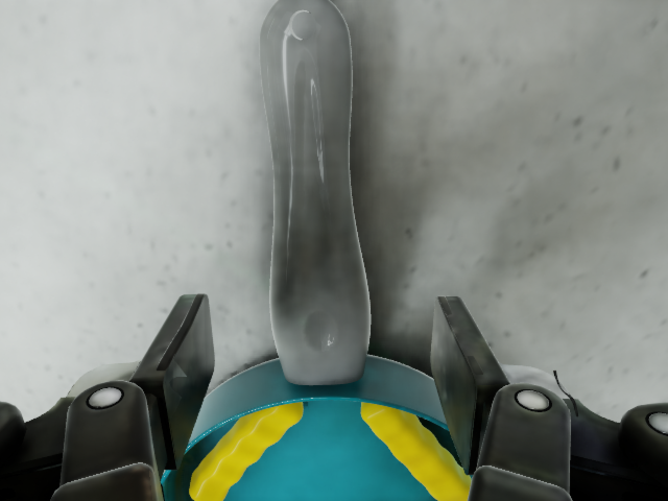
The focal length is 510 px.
[request] Of the two, the spot at pixel x=583, y=458 and the spot at pixel x=367, y=377, which is closest to the camera? Answer in JSON.
[reply] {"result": "spot at pixel x=583, y=458"}
[request] Figure out whether the spot at pixel x=280, y=60 or the spot at pixel x=212, y=127 is nearer the camera. Answer in JSON.
[reply] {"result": "spot at pixel x=280, y=60"}
[request] The spot at pixel x=102, y=150 — depth? Use millimetres. Answer in JSON.
[reply] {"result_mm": 139}
[request] Could you estimate how far the spot at pixel x=468, y=106 is from the camera? Use millimetres. Answer in JSON.
[reply] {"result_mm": 135}
[request] Tell me how far it is between the spot at pixel x=583, y=458 and the spot at pixel x=258, y=191. Use millimetres. Answer in JSON.
[reply] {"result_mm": 100}
